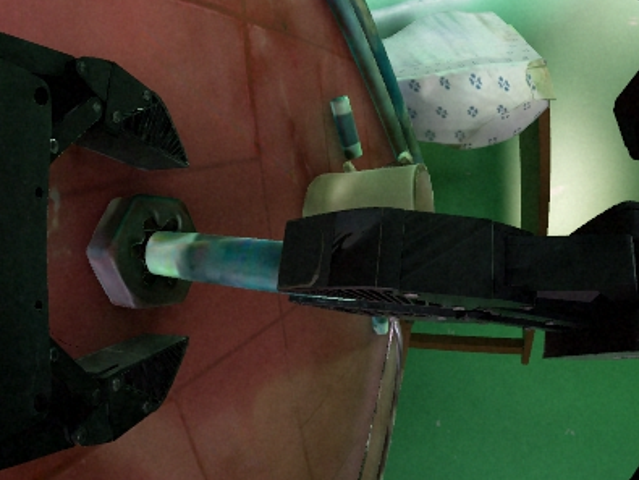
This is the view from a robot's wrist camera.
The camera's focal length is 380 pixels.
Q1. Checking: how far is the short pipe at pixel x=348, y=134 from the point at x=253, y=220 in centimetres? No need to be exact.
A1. I get 18 centimeters.

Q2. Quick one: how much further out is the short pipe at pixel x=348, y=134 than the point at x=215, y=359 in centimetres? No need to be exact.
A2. Looks like 17 centimeters.

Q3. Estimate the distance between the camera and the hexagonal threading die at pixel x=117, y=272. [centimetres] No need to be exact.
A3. About 15 centimeters from the camera.

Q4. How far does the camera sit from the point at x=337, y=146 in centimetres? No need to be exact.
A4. Somewhere near 41 centimeters.

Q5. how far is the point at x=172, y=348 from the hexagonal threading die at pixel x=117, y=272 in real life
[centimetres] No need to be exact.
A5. That's roughly 4 centimeters.

